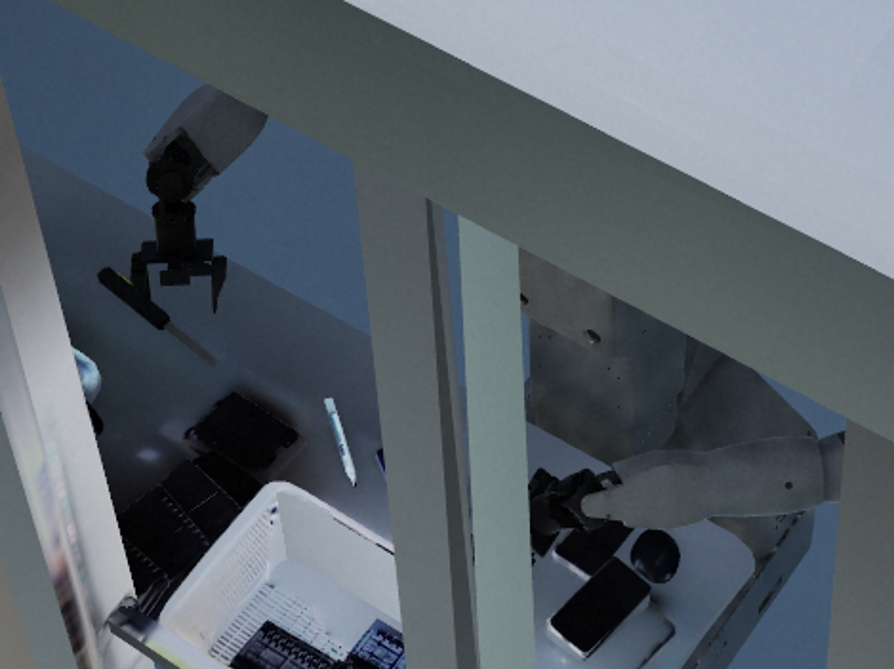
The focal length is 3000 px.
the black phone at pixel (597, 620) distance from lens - 14ft
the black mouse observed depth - 14ft
